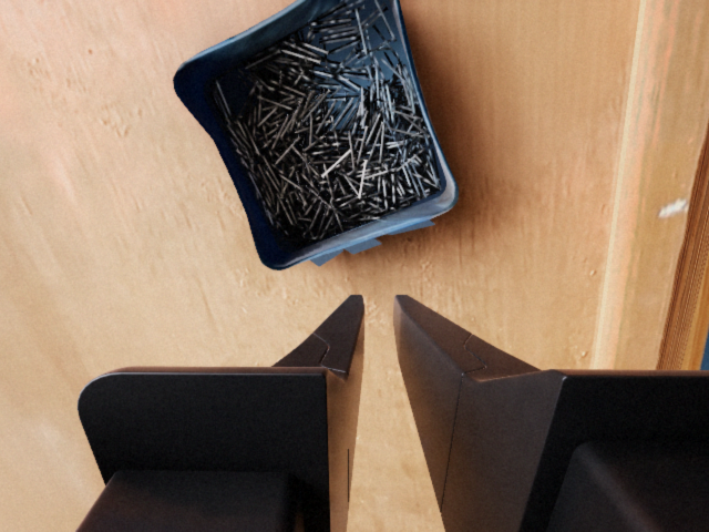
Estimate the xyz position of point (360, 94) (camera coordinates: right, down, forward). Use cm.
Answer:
(0.2, -8.6, 16.9)

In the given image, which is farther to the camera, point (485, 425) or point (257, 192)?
point (257, 192)

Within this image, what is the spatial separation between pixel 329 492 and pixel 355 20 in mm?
186

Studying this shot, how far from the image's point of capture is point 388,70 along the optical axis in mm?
166

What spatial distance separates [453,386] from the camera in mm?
64

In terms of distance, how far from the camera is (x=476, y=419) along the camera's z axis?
0.056m

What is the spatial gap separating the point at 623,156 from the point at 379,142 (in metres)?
0.124

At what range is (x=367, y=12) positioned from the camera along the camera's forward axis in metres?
0.158

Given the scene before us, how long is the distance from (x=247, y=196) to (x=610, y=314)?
0.223m

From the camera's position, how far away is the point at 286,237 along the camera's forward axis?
0.199 m

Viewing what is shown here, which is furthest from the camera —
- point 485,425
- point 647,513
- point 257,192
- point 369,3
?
point 257,192

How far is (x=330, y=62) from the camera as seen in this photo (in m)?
0.165

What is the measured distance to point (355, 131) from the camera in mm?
177

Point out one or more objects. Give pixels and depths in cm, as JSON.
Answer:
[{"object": "blue nail tray", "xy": [198, 100], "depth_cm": 16.7}]

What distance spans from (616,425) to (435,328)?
4.2cm

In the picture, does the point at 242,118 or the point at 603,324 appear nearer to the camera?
the point at 242,118

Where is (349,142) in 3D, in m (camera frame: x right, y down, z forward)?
(-0.003, -0.064, 0.173)

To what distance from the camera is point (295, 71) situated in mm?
166
